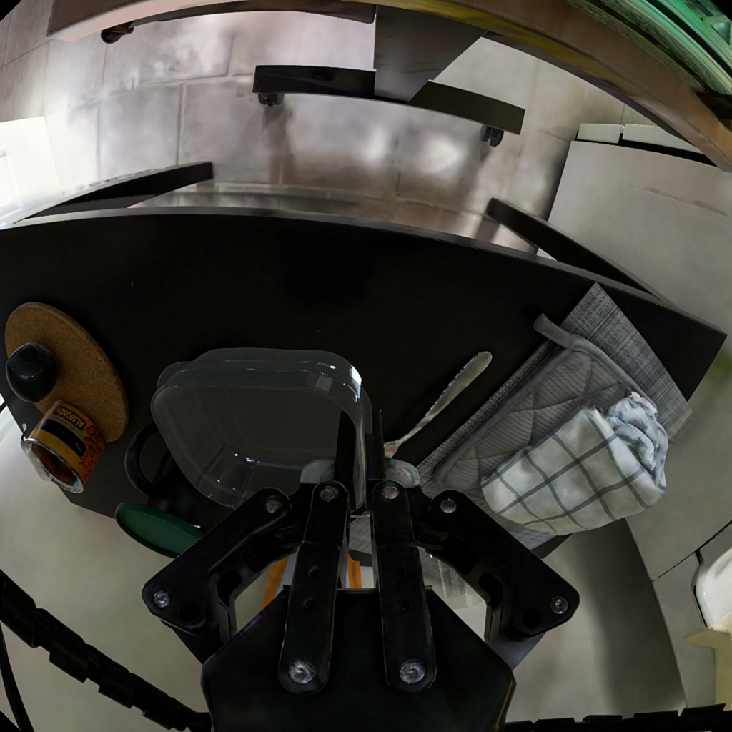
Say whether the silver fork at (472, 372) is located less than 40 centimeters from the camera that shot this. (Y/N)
Y.

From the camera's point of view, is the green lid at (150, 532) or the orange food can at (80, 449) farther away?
My answer is the orange food can.

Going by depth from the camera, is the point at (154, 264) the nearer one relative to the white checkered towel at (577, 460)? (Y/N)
Y.

